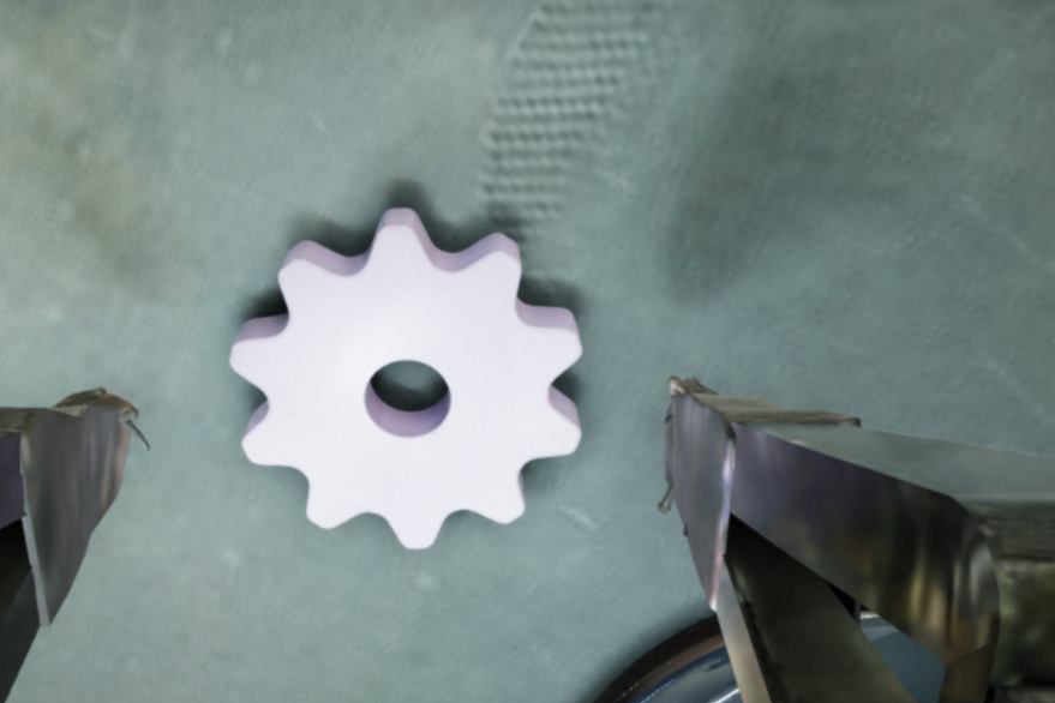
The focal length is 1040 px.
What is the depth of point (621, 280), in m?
0.16
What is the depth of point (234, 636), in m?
0.19
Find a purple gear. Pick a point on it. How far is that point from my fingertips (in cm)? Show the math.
Where the fingertips would meet: at (404, 422), depth ≈ 14.1 cm
Purple gear: at (337, 419), depth ≈ 15.9 cm
Ahead = object depth - fingertip depth = 15.9 - 14.1 = 1.8 cm
Right of the fingertips ≈ -1.1 cm
Down from the fingertips ≈ 0.0 cm
Distance = √(ahead² + right² + down²) = √(1.8² + (-1.1)² + 0.0²) = 2.1 cm
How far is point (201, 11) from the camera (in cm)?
14.2
